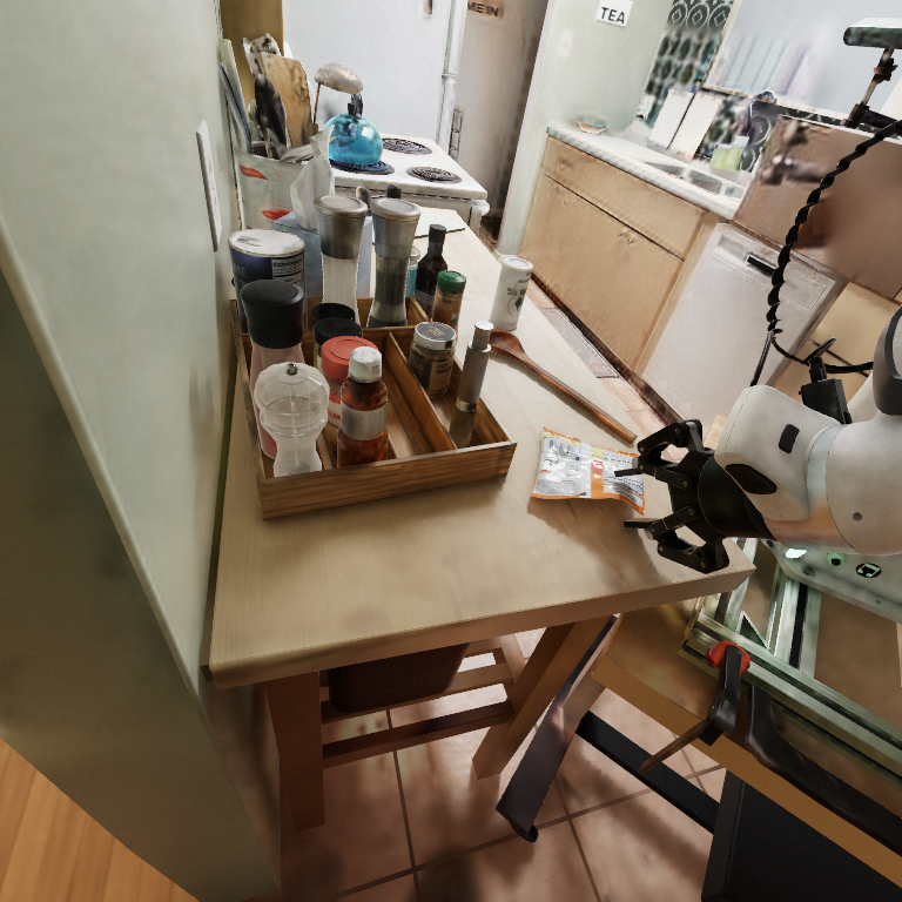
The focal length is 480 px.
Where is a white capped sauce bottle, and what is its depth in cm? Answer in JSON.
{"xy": [354, 439], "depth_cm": 45.3}
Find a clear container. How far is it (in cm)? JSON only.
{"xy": [300, 417], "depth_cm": 39.8}
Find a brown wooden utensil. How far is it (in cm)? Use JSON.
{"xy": [507, 347], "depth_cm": 78.5}
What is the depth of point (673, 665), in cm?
52.2
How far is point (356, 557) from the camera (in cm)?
44.4
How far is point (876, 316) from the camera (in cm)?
149.0
